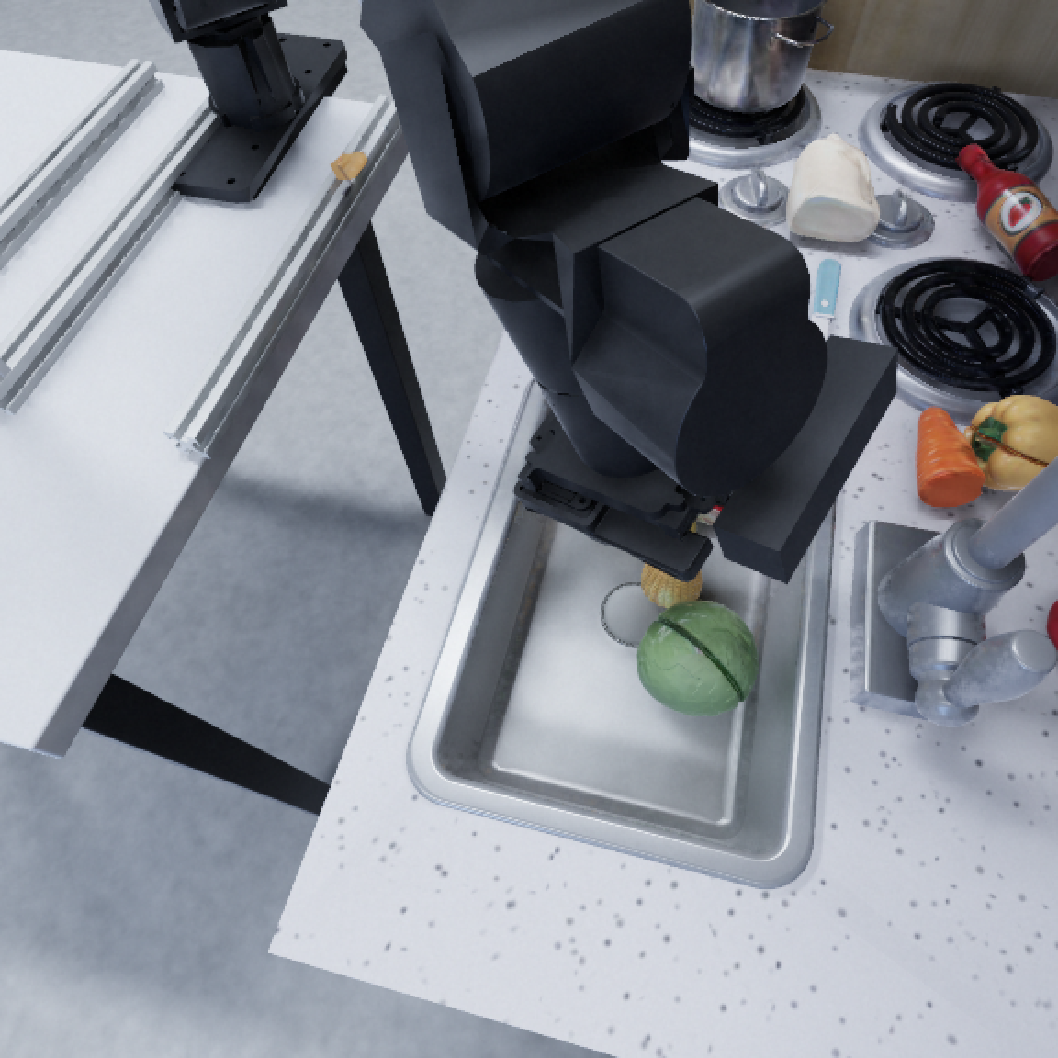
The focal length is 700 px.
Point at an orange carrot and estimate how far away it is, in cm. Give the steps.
Location: (952, 456)
Opposite edges: (919, 417), (960, 504)
Apparent size = √((960 − 919)² + (504 − 417)²) = 96 px
Actual size ≈ 5.4 cm
Distance from the camera = focal length × actual size / apparent size = 700 × 5.4 / 96 = 39.4 cm
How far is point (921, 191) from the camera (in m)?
0.504
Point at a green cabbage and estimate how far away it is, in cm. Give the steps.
Location: (739, 654)
Opposite edges: (683, 602), (756, 674)
Apparent size = √((756 − 683)² + (674 − 602)²) = 103 px
Actual size ≈ 5.2 cm
Distance from the camera = focal length × actual size / apparent size = 700 × 5.2 / 103 = 35.3 cm
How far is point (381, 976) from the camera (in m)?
0.282
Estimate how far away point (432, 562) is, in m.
0.370
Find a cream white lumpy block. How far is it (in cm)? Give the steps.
Location: (820, 193)
Opposite edges: (790, 188), (874, 188)
Apparent size = 874 − 790 = 84 px
Actual size ≈ 5.3 cm
Distance from the camera = focal length × actual size / apparent size = 700 × 5.3 / 84 = 44.2 cm
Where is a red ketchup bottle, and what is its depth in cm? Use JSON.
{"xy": [1033, 241], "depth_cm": 43.6}
